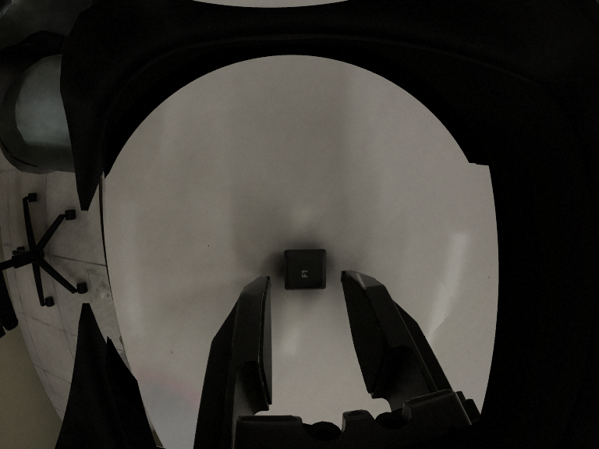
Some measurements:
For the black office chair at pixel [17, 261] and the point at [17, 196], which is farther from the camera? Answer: point at [17, 196]
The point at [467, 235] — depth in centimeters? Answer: 12.2
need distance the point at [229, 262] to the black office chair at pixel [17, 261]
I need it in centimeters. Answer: 113.3
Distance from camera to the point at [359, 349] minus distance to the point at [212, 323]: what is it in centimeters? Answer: -3.6
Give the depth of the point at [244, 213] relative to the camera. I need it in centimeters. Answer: 11.4
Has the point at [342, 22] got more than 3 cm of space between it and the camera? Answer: no
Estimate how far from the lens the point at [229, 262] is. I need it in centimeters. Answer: 11.6
